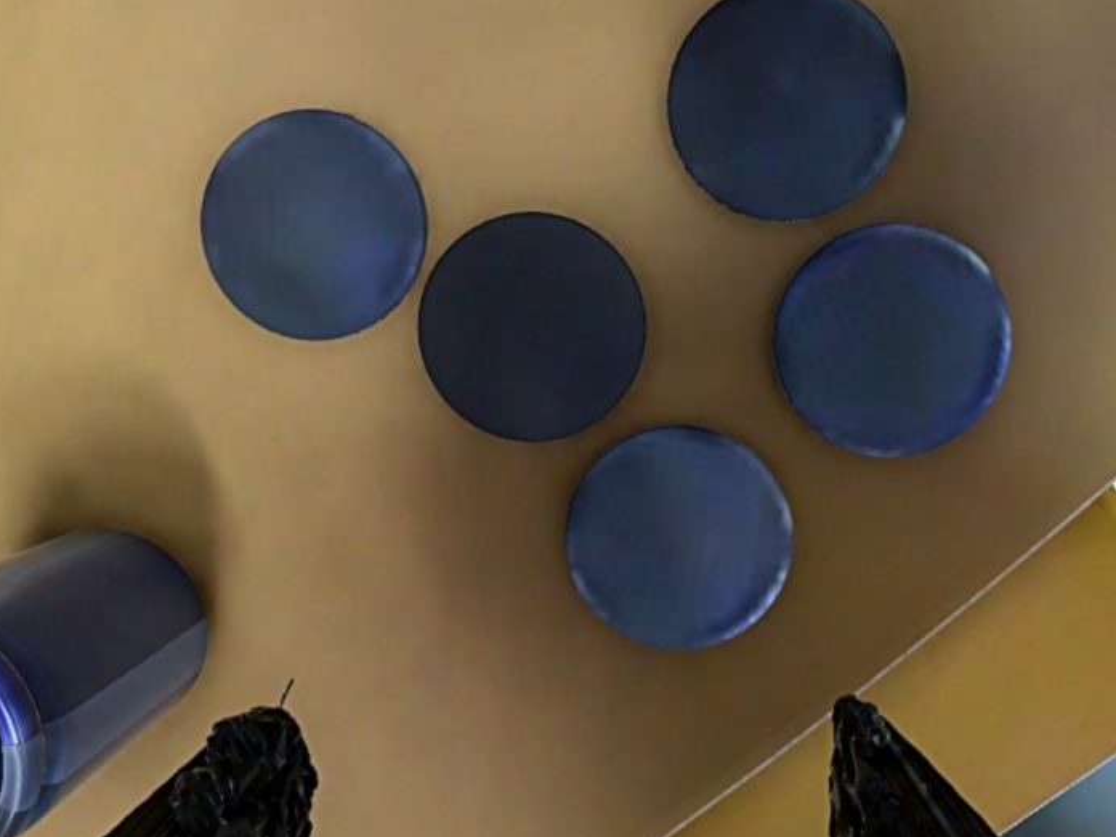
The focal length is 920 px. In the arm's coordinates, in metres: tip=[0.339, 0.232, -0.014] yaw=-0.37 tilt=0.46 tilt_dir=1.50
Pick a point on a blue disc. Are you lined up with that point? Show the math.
Blue disc: pixel (661, 574)
Where the gripper would land: (641, 556)
Offset right in the image ≈ 0.004 m
Offset up in the image ≈ -0.003 m
Image right, in the arm's axes = (cos(yaw), sin(yaw)) = (cos(-0.37), sin(-0.37)) = (0.932, -0.362)
Image up, in the arm's axes = (-sin(yaw), cos(yaw)) = (0.362, 0.932)
Move = offset right × image right + offset up × image up = 0.004 × (0.932, -0.362) + (-0.003) × (0.362, 0.932) = (0.003, -0.004) m
Goal = tip + move = (0.339, 0.232) + (0.003, -0.004) = (0.342, 0.228) m
Distance to move = √(0.003² + (-0.004)²) = 0.005 m
Lined up (within 0.02 m)? 0.005 < 0.02, so yes
